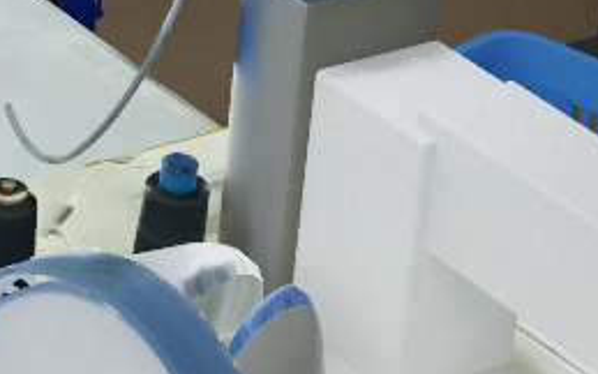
Less than 1 m between the lens and the point at (435, 54)? Answer yes or no. no
Find the distance between the point at (174, 167) and the camera. ~2.54 m
How far does the point at (257, 121) lie from the point of view of this shot? ~2.54 m
Between the point at (368, 202) and the point at (174, 167), what's the distance? ~0.16 m
how far away is the point at (294, 206) from the camera in this shot ~2.54 m
Tell me the distance between the point at (257, 121) and the point at (289, 188). ~0.05 m
